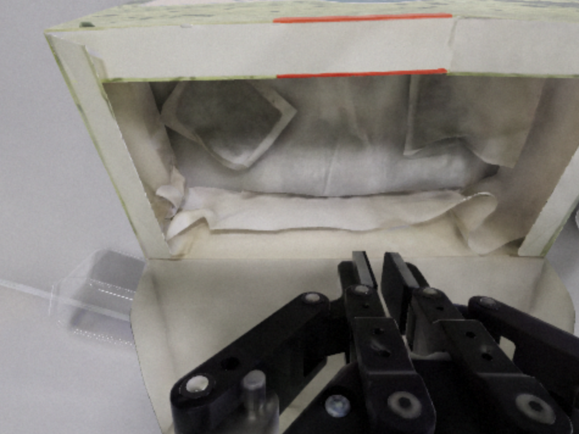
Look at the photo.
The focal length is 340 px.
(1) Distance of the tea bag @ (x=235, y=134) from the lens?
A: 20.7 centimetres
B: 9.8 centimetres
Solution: A
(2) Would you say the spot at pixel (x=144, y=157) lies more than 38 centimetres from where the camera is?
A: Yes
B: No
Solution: B
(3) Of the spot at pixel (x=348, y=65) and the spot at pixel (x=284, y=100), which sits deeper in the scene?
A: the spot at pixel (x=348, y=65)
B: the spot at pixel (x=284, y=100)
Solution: B
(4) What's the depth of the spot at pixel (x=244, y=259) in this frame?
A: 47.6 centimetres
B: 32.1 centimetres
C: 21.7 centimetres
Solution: C
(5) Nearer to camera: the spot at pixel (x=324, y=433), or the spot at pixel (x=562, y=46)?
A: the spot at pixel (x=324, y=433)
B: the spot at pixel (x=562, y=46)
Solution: A
